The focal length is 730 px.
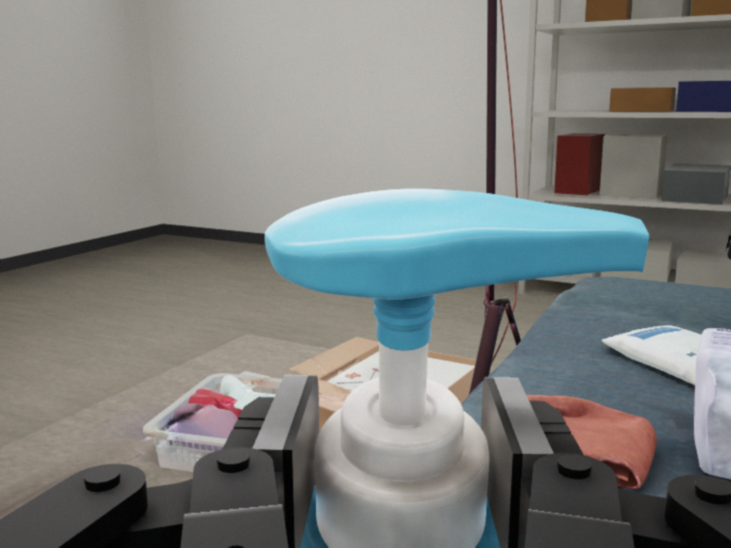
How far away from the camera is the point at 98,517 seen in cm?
9.8

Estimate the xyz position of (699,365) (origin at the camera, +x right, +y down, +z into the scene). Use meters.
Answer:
(0.275, 0.076, 0.603)

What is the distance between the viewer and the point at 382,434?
0.135 meters

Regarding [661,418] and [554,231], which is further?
[661,418]

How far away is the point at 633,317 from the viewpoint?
101.8 cm

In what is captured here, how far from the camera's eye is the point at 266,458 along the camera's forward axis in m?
0.114

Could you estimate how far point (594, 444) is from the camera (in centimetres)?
58.9

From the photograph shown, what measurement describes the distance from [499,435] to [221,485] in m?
0.052

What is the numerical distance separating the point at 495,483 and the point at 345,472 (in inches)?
1.10

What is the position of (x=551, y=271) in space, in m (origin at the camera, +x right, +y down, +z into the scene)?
(0.030, 0.000, 0.118)

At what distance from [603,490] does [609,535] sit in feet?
0.066

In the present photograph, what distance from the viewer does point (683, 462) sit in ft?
2.028

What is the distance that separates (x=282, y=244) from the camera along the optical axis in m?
0.121

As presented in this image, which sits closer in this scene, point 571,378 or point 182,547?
point 182,547

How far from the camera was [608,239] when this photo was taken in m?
0.117

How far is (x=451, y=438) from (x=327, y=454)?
0.025 m

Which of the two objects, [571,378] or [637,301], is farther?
[637,301]
